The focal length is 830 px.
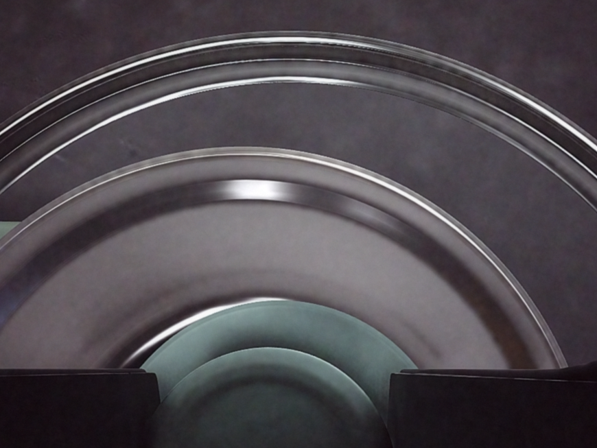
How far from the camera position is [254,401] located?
92mm

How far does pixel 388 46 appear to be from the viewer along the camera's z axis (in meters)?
0.150

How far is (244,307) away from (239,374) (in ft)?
0.096

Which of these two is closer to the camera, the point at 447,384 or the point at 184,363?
the point at 447,384

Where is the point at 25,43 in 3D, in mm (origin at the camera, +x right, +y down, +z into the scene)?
(-127, -84, 389)

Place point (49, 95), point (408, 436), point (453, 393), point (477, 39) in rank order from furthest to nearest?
1. point (477, 39)
2. point (49, 95)
3. point (408, 436)
4. point (453, 393)

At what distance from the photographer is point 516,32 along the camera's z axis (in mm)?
387

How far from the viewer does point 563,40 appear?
0.385 metres

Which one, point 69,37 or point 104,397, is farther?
point 69,37

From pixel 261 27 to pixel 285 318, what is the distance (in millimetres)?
291

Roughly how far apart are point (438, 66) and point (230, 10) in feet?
0.860

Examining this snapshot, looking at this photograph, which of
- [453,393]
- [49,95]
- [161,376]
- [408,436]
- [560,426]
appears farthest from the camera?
[49,95]

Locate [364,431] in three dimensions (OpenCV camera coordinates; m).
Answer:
(0.007, 0.023, 0.090)

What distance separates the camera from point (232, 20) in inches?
15.44

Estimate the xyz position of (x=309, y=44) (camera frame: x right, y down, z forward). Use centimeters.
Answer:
(0.2, -3.3, 15.2)

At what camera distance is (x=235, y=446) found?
0.297 feet

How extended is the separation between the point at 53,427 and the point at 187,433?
0.094ft

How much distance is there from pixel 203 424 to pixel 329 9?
327 millimetres

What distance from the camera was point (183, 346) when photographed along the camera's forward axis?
11.9 centimetres

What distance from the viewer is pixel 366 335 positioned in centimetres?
11.9

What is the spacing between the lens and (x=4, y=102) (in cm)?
37.8

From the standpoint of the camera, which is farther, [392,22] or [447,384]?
[392,22]
